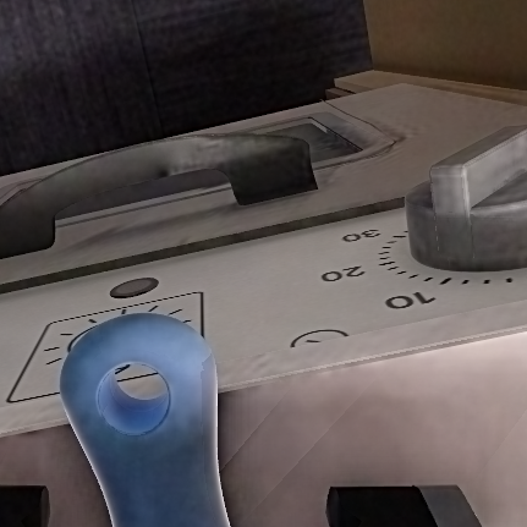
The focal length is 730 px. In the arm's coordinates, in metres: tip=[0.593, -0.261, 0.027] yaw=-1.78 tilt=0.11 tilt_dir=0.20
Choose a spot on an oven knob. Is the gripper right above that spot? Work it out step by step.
Oven knob: pixel (501, 193)
Where the gripper would land: (188, 482)
Offset right in the picture ≈ 0.066 m
Offset up in the picture ≈ 0.027 m
Picture right, in the arm's axes = (cos(yaw), sin(yaw)) = (cos(-1.78), sin(-1.78)) = (-0.208, -0.978)
Picture up, in the arm's axes = (-sin(yaw), cos(yaw)) = (0.978, -0.208)
Move = offset right × picture right + offset up × picture up = 0.066 × (-0.208, -0.978) + 0.027 × (0.978, -0.208) = (0.013, -0.070) m
Goal = tip + move = (0.593, -0.261) + (0.013, -0.070) = (0.606, -0.331) m
Length of the move = √(0.013² + (-0.070)²) = 0.071 m
Lined up (within 0.02 m)? 0.071 ≥ 0.02, so no
